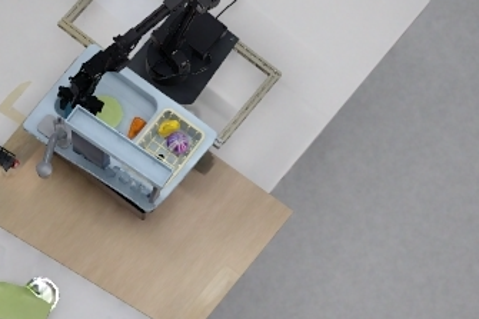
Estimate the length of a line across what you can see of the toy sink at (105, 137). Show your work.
Real size ~ 34.4 cm
Opposite edges: (45, 94), (175, 188)
Apparent size = sqrt((175 - 45)**2 + (188 - 94)**2) = 160 px
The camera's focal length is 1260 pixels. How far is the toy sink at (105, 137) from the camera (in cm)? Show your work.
Distance = focal length * real size / apparent size = 1260 * 34.4 / 160 = 270.9 cm
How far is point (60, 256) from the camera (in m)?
2.744
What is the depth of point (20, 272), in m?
2.740
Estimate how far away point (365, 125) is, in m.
3.677
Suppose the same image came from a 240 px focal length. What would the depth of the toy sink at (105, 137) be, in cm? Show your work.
Distance = focal length * real size / apparent size = 240 * 34.4 / 160 = 51.6 cm
